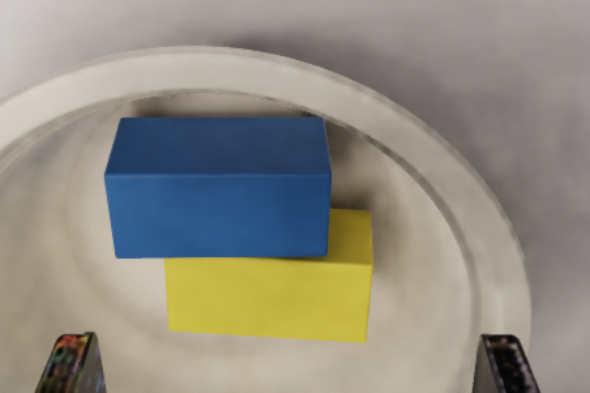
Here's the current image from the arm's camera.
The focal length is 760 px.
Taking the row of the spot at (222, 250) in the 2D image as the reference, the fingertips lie below it.
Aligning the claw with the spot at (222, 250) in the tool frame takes 2 cm left and 1 cm down.
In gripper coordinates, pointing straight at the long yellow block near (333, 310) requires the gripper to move down.
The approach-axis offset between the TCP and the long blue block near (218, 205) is 5 cm.
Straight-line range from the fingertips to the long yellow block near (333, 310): 6 cm.
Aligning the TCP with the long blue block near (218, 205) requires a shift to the left.
